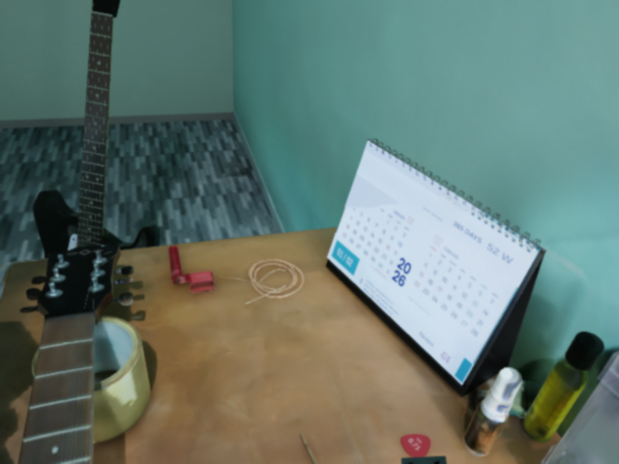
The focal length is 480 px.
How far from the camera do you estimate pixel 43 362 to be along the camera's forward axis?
404 mm

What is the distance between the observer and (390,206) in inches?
22.88

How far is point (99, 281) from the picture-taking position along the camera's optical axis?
51.5 cm

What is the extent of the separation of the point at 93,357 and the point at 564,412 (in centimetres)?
43.3

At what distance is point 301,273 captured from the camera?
0.673 meters

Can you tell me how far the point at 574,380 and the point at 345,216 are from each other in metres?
0.320

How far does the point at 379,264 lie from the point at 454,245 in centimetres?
11.3

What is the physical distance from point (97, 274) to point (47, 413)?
185 mm

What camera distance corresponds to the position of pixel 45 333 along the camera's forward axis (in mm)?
429

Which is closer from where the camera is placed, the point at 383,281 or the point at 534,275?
the point at 534,275

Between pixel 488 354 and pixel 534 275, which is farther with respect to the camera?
pixel 488 354

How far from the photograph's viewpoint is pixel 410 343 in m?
0.579

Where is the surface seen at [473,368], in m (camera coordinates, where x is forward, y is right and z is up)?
(0.512, 0.173, -0.145)

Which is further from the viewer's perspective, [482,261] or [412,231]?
[412,231]

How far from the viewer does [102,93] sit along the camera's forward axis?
3.113 feet

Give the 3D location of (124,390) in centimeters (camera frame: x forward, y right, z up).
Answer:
(43.7, -16.7, -14.3)

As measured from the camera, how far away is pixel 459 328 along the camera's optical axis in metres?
0.517
